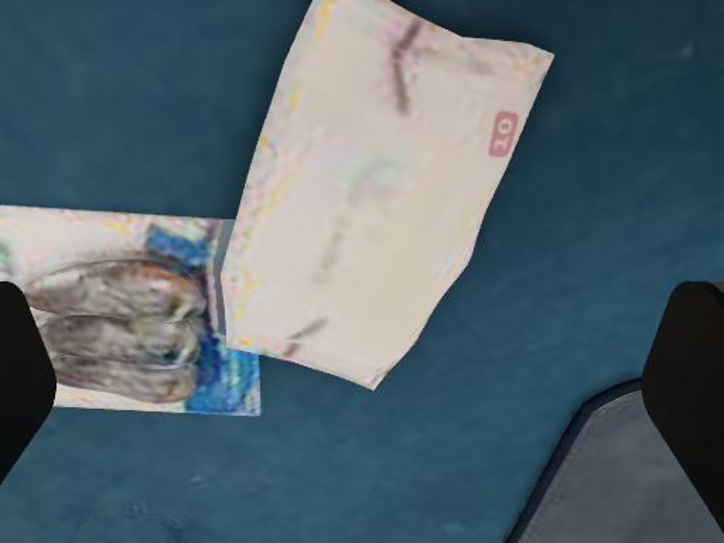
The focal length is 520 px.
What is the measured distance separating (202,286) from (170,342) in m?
0.03

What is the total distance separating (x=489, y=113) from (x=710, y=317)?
0.15 metres

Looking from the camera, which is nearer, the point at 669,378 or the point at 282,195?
the point at 669,378

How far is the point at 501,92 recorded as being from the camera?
7.77 inches

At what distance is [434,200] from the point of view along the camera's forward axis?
206 mm

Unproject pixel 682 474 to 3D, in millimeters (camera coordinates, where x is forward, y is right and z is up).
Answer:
(329, 204, -129)

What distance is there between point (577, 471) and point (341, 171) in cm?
25.3

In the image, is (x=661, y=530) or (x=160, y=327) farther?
(x=661, y=530)

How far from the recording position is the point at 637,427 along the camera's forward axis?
30.7cm

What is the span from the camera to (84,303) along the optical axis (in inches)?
9.59

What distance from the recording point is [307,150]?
20.0cm

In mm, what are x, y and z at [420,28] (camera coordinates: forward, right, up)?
(191, 22, 90)

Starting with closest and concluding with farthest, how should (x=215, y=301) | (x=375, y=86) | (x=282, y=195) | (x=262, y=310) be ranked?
(x=375, y=86)
(x=282, y=195)
(x=262, y=310)
(x=215, y=301)

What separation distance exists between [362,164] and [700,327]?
0.15 m

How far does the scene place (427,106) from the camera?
0.19m

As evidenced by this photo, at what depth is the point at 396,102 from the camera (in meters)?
0.19

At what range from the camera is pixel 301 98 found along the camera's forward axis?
0.19 m
